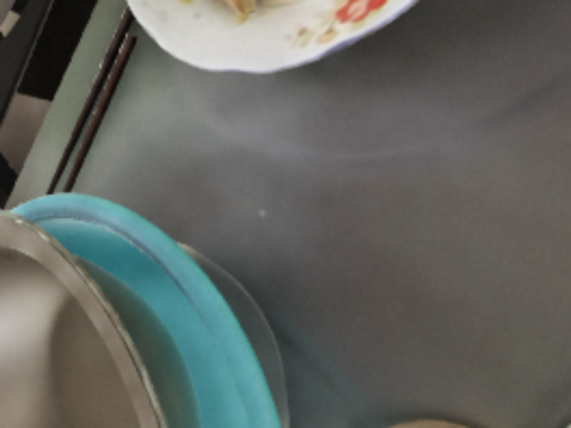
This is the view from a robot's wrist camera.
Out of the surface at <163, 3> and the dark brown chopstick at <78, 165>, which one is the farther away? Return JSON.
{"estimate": "dark brown chopstick at <78, 165>"}

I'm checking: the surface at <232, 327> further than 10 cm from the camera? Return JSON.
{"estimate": true}

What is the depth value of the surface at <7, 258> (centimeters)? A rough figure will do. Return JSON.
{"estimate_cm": 18}

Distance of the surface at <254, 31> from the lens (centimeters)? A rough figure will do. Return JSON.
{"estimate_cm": 22}

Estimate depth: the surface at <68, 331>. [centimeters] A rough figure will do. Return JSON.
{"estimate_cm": 21}

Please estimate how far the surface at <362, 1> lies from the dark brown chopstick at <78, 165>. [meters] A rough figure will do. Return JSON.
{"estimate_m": 0.22}

